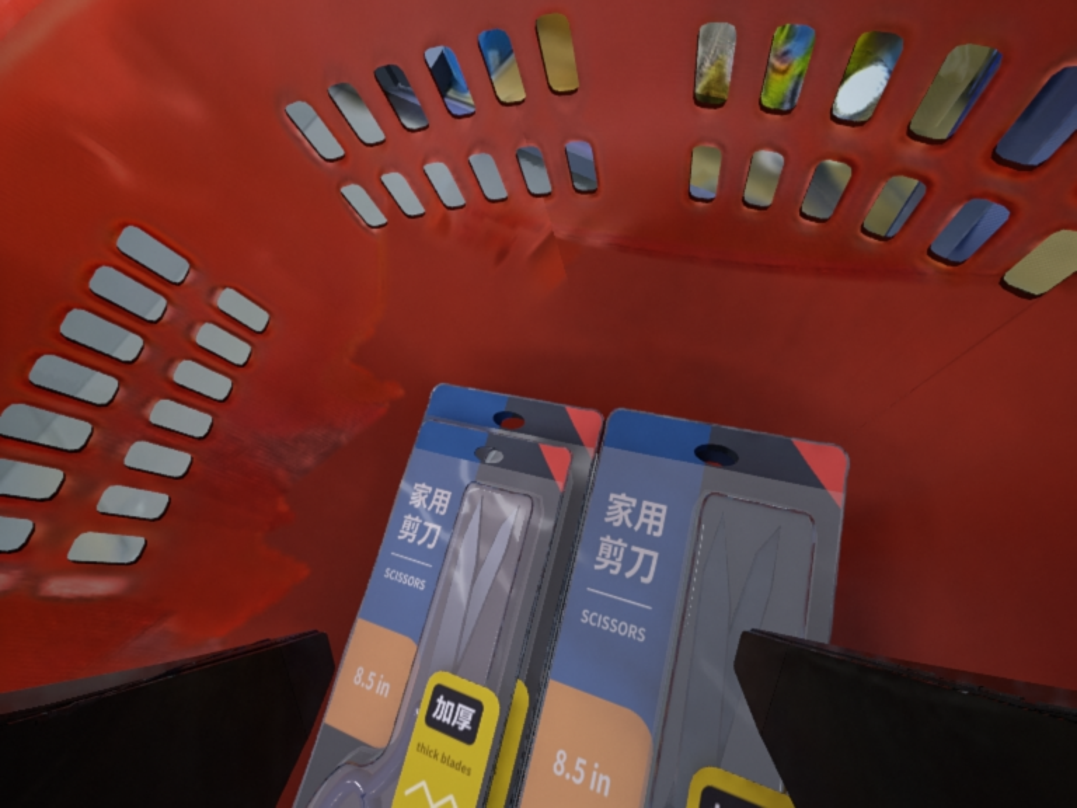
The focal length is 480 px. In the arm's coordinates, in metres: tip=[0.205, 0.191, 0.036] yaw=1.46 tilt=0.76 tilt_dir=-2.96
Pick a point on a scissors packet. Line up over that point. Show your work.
Scissors packet: at (452, 564)
Going straight down, the gripper lands at: (602, 595)
Error right in the image ≈ -0.063 m
Error up in the image ≈ 0.011 m
Image right, in the arm's axes = (cos(yaw), sin(yaw)) = (cos(1.46), sin(1.46)) = (0.111, 0.994)
Image up, in the arm's axes = (-sin(yaw), cos(yaw)) = (-0.994, 0.111)
Move = error right × image right + error up × image up = -0.063 × (0.111, 0.994) + 0.011 × (-0.994, 0.111) = (-0.018, -0.061) m
Goal = tip + move = (0.205, 0.191) + (-0.018, -0.061) = (0.187, 0.130) m
Distance to move = √((-0.018)² + (-0.061)²) = 0.064 m
Lined up before moving (within 0.02 m)? 0.064 ≥ 0.02, so no
